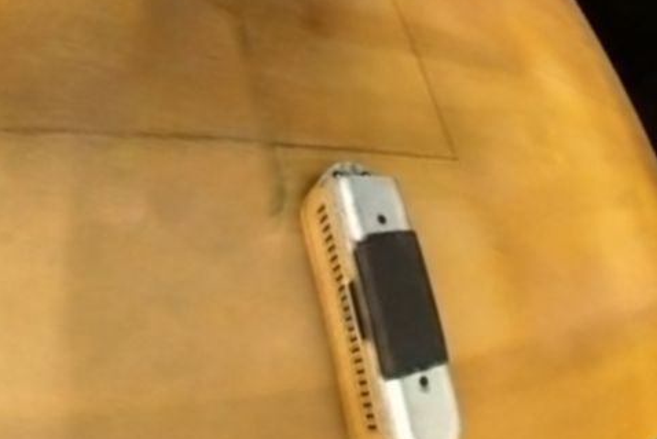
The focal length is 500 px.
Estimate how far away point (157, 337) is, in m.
0.117
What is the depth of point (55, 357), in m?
0.103
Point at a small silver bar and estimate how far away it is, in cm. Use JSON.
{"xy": [380, 286], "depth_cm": 12.2}
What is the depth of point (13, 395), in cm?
9.4
